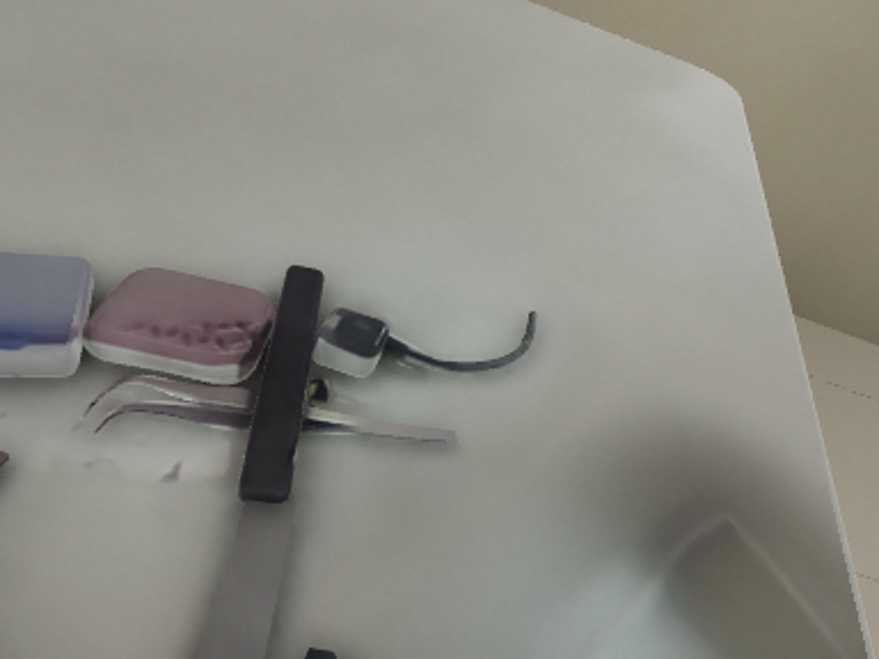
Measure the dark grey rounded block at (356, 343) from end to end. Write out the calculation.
Actual size ≈ 2.4 cm
Opposite edges: (318, 331), (382, 352)
Apparent size = √((382 - 318)² + (352 - 331)²) = 67 px
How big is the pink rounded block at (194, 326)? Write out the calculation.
Actual size ≈ 5.8 cm
Opposite edges: (98, 307), (267, 342)
Apparent size = √((267 - 98)² + (342 - 307)²) = 173 px
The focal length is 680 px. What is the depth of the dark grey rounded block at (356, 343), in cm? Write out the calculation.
Distance = focal length × actual size / apparent size = 680 × 2.4 / 67 = 24.4 cm
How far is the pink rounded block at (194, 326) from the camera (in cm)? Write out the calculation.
Distance = focal length × actual size / apparent size = 680 × 5.8 / 173 = 22.8 cm
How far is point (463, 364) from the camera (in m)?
0.272
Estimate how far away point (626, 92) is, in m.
0.576
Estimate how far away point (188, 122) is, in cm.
35.0
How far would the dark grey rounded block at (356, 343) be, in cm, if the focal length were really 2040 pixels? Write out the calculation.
Distance = focal length × actual size / apparent size = 2040 × 2.4 / 67 = 73.1 cm
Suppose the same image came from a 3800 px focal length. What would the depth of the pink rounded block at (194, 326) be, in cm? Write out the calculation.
Distance = focal length × actual size / apparent size = 3800 × 5.8 / 173 = 127.4 cm
